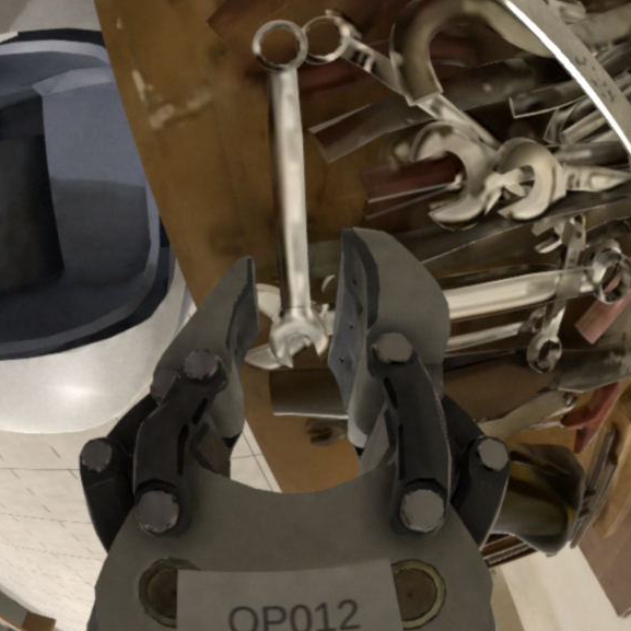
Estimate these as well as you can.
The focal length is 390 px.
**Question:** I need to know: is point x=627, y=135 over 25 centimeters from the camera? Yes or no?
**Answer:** no

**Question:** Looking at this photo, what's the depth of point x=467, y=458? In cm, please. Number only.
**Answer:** 7.7

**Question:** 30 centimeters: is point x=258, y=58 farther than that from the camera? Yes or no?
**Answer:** no

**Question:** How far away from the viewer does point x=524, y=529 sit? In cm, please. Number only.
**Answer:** 25.3

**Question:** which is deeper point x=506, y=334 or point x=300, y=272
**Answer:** point x=506, y=334

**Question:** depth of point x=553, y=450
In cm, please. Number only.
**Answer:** 28.0

